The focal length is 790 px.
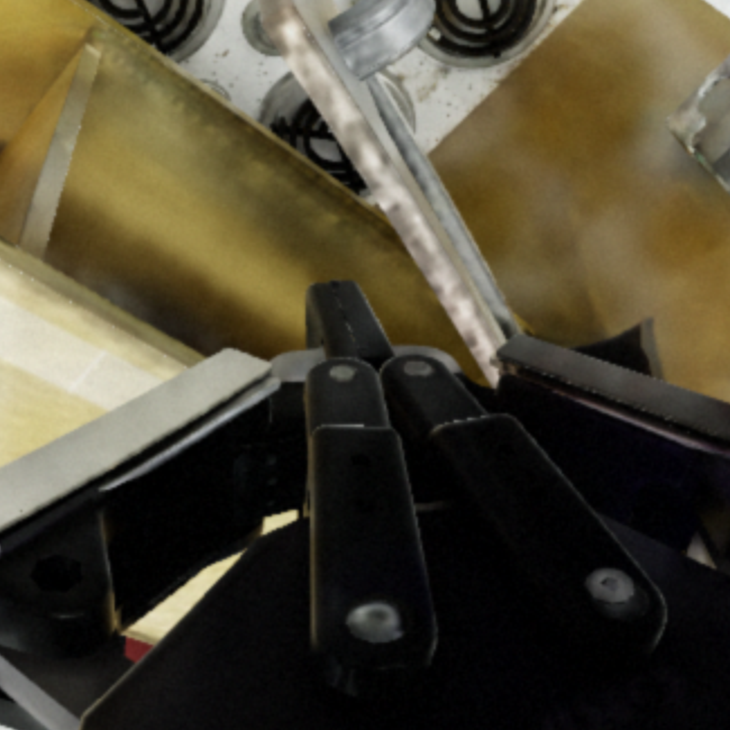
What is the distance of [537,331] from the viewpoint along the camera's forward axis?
1.596 feet

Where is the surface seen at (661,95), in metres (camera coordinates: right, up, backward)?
(0.202, 0.165, -0.481)

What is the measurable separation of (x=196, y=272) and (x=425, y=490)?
320mm

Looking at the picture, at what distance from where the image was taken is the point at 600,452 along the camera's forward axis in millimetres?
122

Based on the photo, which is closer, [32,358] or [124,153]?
[32,358]

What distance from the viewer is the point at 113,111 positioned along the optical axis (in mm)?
336

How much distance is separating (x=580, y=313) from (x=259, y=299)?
191 millimetres

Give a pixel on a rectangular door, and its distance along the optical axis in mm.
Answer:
(436, 245), 216 mm

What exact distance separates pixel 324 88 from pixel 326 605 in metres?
0.133

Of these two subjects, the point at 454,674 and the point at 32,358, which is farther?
the point at 32,358

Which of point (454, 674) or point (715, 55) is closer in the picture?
point (454, 674)

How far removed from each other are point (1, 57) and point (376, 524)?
1.023ft

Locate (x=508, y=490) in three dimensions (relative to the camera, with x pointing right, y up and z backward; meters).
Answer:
(0.017, -0.015, -0.095)

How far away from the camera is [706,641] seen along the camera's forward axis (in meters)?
0.081

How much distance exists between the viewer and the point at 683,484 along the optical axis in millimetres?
113

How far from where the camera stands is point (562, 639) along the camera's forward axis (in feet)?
0.261

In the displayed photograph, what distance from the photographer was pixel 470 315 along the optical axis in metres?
0.237

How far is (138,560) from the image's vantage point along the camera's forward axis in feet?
0.340
